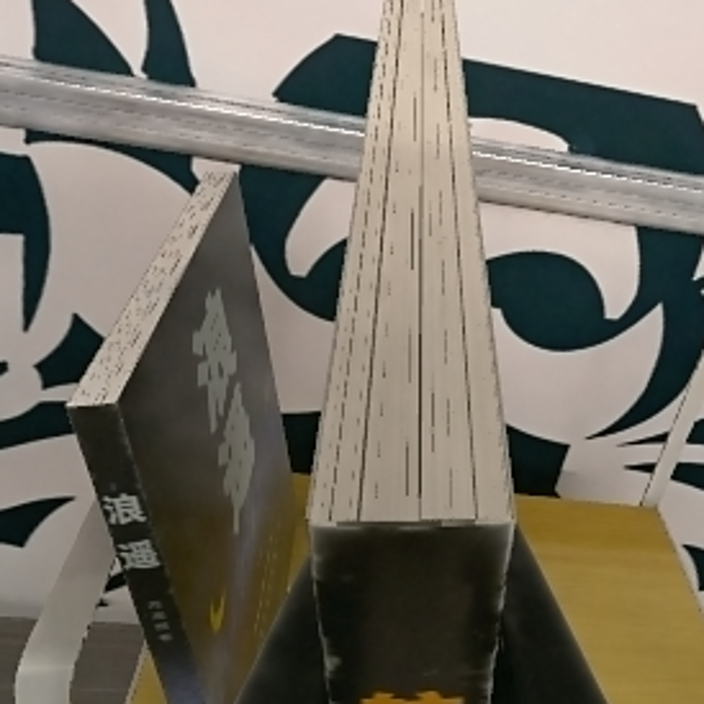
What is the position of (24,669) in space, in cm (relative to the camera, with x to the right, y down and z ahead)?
(-7.3, 6.7, 19.9)

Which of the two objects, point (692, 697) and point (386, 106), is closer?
point (386, 106)

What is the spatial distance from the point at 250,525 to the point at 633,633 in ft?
0.730

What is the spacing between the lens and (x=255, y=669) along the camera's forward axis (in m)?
0.079

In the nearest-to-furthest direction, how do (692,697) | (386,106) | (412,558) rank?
(412,558)
(386,106)
(692,697)

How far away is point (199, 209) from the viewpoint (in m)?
0.270

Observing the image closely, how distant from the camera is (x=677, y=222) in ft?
1.285

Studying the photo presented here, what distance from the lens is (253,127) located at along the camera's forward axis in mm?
366

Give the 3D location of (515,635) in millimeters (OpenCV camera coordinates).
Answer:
(17, 27, 77)

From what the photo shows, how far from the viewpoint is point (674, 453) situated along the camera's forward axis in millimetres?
442

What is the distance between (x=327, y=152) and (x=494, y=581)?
1.169ft

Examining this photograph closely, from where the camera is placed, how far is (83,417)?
0.620ft

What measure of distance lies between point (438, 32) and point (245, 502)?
23.5 centimetres

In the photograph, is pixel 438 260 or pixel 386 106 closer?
pixel 438 260

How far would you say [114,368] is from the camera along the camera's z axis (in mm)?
197

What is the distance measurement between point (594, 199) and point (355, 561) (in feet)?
1.272

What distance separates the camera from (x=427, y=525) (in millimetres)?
48

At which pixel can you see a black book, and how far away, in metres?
(217,589), 0.272 metres
